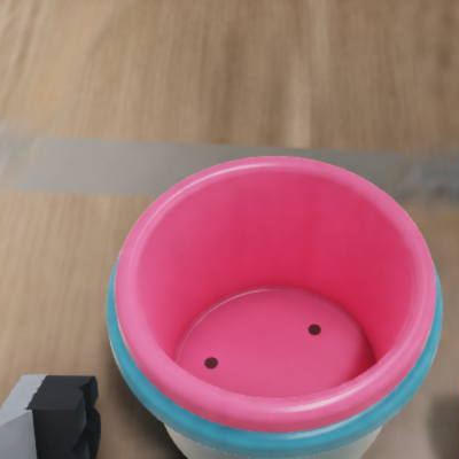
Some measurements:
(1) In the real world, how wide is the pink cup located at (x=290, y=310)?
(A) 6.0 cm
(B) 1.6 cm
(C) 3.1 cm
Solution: (A)
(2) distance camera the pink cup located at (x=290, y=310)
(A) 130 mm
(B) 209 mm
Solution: (B)
